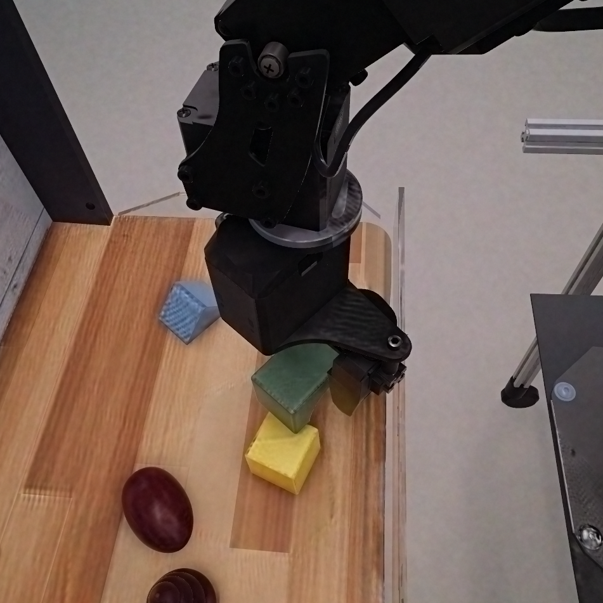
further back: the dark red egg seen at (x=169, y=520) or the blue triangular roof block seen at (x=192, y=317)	blue triangular roof block
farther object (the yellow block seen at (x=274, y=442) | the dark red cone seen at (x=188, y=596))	yellow block
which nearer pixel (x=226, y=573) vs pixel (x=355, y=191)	pixel (x=355, y=191)
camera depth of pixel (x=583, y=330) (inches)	12.8
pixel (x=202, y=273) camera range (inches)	15.4
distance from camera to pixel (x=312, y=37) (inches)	5.0
